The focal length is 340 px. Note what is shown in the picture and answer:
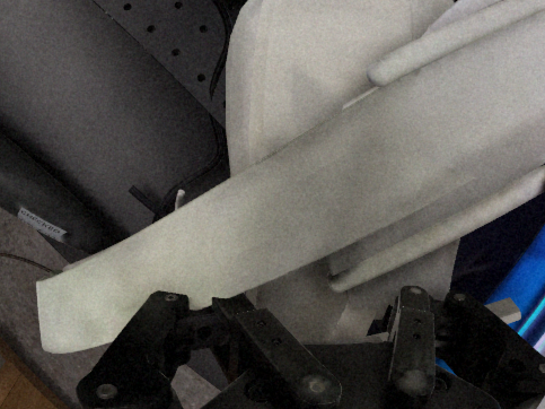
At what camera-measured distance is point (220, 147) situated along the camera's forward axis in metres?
0.235

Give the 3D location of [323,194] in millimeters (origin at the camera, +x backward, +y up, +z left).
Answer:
(-108, 3, -16)

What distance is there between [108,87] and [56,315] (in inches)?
6.48

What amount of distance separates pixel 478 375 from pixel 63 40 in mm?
312

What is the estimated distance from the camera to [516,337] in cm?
9.2

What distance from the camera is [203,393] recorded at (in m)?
1.141

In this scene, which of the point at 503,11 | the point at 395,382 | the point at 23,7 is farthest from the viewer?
the point at 23,7

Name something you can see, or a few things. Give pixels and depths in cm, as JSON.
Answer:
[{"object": "off-white plastic assembly", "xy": [438, 139], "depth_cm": 10.6}]

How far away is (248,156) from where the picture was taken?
11.6 cm

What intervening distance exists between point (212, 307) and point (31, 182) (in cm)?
16.4

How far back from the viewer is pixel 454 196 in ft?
0.368

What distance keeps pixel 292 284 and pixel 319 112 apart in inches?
2.44

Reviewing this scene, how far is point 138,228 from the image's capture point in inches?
9.58

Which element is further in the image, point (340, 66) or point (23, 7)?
point (23, 7)

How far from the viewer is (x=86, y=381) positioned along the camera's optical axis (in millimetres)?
67

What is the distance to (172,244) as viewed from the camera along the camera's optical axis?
11.2 centimetres

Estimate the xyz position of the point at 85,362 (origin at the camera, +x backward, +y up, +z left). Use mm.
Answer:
(-1019, -566, 672)

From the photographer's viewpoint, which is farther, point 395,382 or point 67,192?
point 67,192
